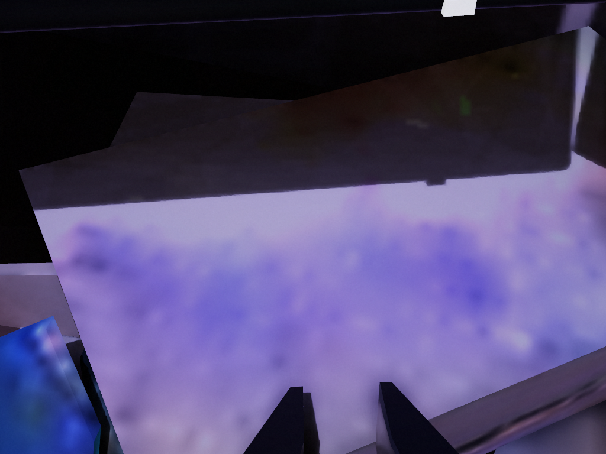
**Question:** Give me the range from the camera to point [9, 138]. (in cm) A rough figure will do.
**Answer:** Approximately 24 centimeters.

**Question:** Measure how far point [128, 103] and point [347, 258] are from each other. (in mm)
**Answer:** Somewhere around 147 millimeters.

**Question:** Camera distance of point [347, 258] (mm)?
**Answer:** 128 millimeters or so.

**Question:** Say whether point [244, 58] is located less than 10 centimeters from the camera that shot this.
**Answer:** No

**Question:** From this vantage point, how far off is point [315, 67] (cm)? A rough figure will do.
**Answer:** 27 centimeters from the camera.

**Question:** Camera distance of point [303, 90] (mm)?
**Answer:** Approximately 253 millimeters.

